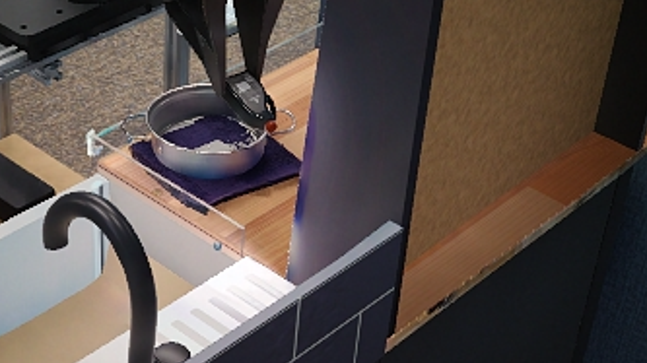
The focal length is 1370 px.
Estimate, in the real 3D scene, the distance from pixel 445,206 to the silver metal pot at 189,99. About 23.0 cm, straight-line.
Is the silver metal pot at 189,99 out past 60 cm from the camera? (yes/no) Yes.
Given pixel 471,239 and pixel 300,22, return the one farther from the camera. Pixel 300,22 is deeper.
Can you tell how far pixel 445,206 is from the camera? Its depth is about 97.4 cm.
